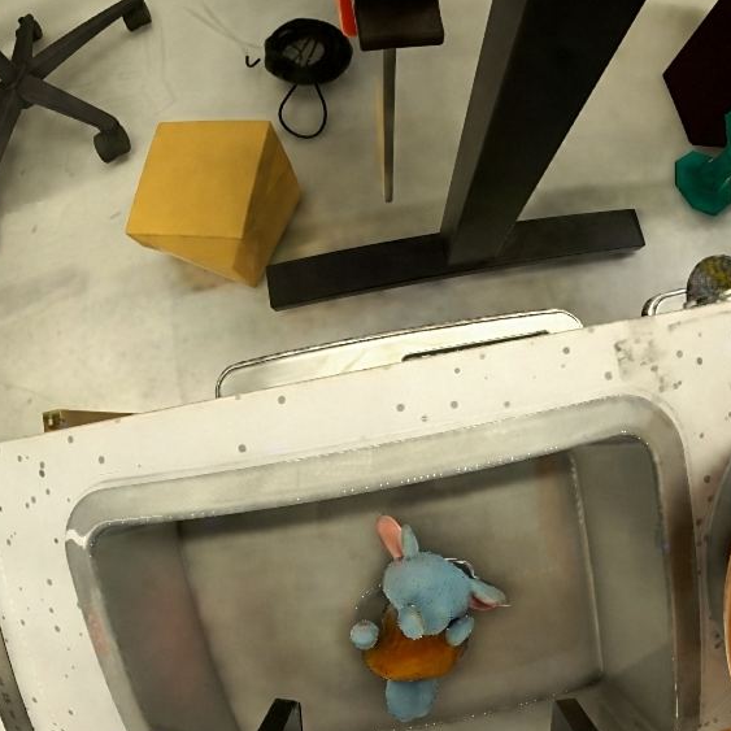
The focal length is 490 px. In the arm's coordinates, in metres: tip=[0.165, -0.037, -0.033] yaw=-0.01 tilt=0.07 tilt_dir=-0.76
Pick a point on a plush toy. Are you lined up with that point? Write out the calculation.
Plush toy: pixel (405, 647)
Spot straight below the gripper: (418, 633)
Gap right in the picture ~ -0.005 m
Gap up in the picture ~ -0.013 m
Picture right, in the arm's axes = (cos(yaw), sin(yaw)) = (cos(-0.01), sin(-0.01)) = (1.000, -0.010)
Picture up, in the arm's axes = (-sin(yaw), cos(yaw)) = (0.010, 1.000)
Move = gap right * picture right + gap up * picture up = -0.005 * (1.000, -0.010) + (-0.013) * (0.010, 1.000) = (-0.005, -0.013) m
Target = tip + move = (0.165, -0.037) + (-0.005, -0.013) = (0.160, -0.050) m
Length of the move = sqrt((-0.005)**2 + (-0.013)**2) = 0.014 m
Lined up (within 0.02 m)? 0.014 < 0.02, so yes
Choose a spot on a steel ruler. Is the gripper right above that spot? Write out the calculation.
Steel ruler: pixel (3, 683)
Spot straight below the gripper: (418, 633)
Gap right in the picture ~ -0.207 m
Gap up in the picture ~ -0.048 m
Picture right, in the arm's axes = (cos(yaw), sin(yaw)) = (cos(-0.01), sin(-0.01)) = (1.000, -0.010)
Picture up, in the arm's axes = (-sin(yaw), cos(yaw)) = (0.010, 1.000)
Move = gap right * picture right + gap up * picture up = -0.207 * (1.000, -0.010) + (-0.048) * (0.010, 1.000) = (-0.207, -0.046) m
Target = tip + move = (0.165, -0.037) + (-0.207, -0.046) = (-0.042, -0.083) m
Length of the move = sqrt((-0.207)**2 + (-0.046)**2) = 0.212 m
Lined up (within 0.02 m)? 0.212 >= 0.02, so no
